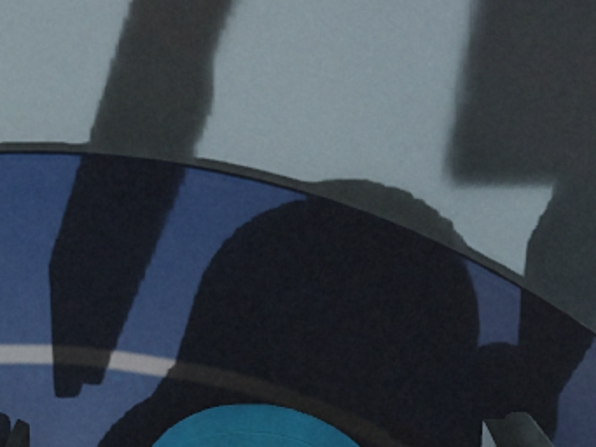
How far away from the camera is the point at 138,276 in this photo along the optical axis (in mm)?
200

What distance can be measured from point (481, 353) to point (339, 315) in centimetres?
2.3

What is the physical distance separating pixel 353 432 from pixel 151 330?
0.036 meters

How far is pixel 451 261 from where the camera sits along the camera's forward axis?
0.201m

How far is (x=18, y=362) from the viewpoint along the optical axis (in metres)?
0.202

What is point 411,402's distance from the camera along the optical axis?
0.206m

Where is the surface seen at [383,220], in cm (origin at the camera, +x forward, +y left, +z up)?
(20.0, -1.3, 0.0)

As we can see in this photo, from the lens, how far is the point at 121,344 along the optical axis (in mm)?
202

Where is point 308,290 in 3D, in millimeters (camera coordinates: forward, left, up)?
(201, -2, -10)

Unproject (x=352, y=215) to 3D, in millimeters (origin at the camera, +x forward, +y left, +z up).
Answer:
(199, -8, 1)

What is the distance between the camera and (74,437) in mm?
205

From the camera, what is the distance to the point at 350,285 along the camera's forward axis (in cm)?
20.1

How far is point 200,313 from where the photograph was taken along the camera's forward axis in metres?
0.201

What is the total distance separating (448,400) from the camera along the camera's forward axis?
0.206 meters
